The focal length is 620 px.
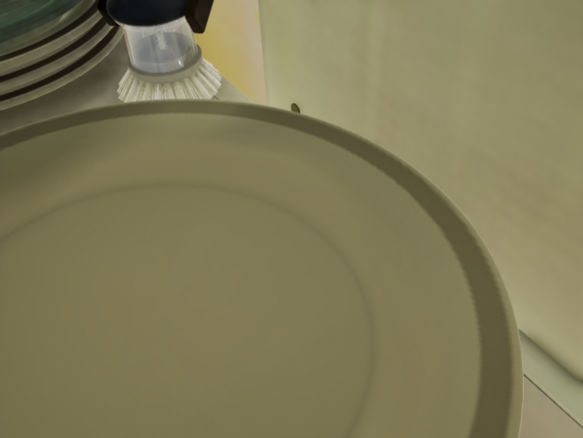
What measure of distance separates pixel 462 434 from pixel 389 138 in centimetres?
19.4

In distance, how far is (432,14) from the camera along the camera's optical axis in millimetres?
263

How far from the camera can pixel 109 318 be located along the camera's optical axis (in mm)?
210

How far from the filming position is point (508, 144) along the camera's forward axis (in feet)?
0.85

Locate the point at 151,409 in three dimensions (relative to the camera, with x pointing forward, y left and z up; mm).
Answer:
(187, 42, -58)

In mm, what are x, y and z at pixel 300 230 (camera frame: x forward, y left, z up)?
(237, -4, -4)

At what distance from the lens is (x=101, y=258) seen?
0.23 metres

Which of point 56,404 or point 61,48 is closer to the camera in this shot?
point 56,404

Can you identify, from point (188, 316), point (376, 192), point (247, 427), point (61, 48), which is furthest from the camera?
point (61, 48)

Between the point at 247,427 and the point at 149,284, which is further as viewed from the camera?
the point at 149,284

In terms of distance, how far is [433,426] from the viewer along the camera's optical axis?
168 mm

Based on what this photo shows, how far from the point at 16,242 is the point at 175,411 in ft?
0.32

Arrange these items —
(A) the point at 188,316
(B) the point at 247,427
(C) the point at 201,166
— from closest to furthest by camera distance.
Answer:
(B) the point at 247,427, (A) the point at 188,316, (C) the point at 201,166

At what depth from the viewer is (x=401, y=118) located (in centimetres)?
31.4

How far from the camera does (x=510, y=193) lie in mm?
272

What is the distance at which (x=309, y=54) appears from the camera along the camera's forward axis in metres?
0.36

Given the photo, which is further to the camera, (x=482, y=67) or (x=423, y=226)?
(x=482, y=67)

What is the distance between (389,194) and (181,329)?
0.297 ft

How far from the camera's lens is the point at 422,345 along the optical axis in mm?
189

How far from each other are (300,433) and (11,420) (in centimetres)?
8.7

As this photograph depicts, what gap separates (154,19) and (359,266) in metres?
0.24

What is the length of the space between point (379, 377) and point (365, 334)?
0.02 m

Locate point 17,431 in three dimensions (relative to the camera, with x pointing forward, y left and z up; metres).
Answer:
(0.183, 0.081, -0.063)
